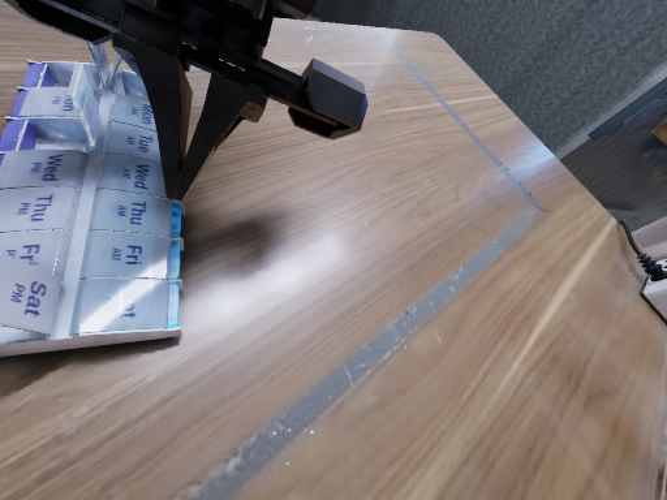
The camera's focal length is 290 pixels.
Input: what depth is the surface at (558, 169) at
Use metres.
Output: 0.572
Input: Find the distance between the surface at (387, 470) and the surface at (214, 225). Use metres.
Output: 0.225
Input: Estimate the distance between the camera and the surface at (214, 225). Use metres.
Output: 0.241
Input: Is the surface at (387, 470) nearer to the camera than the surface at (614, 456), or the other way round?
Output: surface at (387, 470)
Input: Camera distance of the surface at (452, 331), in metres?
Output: 0.284
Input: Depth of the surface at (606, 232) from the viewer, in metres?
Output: 0.521
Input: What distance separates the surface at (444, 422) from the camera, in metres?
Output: 0.237
